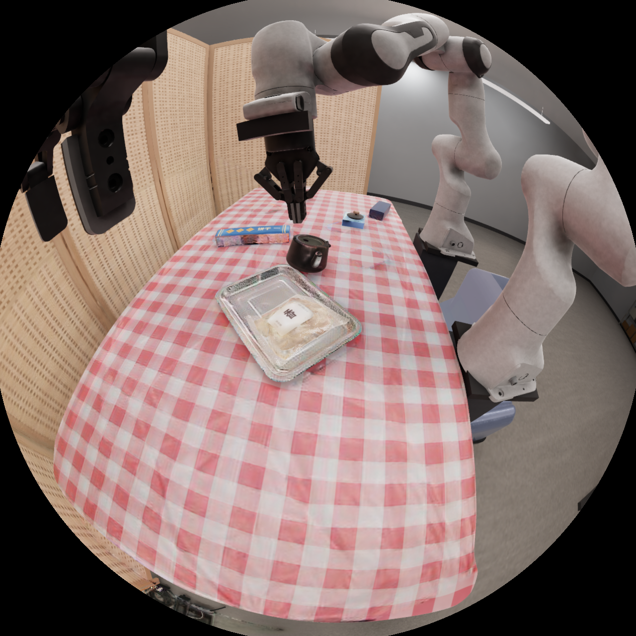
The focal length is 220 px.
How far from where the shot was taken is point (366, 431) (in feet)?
0.901

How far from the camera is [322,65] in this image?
164mm

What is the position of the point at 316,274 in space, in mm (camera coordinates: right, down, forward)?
(-4, -101, 508)

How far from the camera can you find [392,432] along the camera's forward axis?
0.273 metres

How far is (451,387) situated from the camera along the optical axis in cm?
32.2

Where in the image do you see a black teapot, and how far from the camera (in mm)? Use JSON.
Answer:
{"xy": [310, 247], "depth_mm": 448}

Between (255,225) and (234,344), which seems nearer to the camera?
(234,344)

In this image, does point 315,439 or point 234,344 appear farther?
point 234,344

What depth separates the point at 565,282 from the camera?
0.160m

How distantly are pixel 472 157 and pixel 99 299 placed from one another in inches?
47.23

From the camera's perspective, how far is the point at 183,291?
443 millimetres

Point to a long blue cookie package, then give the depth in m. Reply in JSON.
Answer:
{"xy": [247, 237], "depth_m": 0.572}

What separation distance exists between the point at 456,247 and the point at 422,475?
68.7cm

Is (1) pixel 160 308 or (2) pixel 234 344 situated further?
(1) pixel 160 308

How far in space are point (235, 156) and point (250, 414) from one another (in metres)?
1.367

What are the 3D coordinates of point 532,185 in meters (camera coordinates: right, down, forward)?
(0.303, -0.187, 0.170)

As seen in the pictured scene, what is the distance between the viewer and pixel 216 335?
1.211ft

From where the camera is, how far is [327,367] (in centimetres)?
34.2

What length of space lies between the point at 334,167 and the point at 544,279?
1.366 m
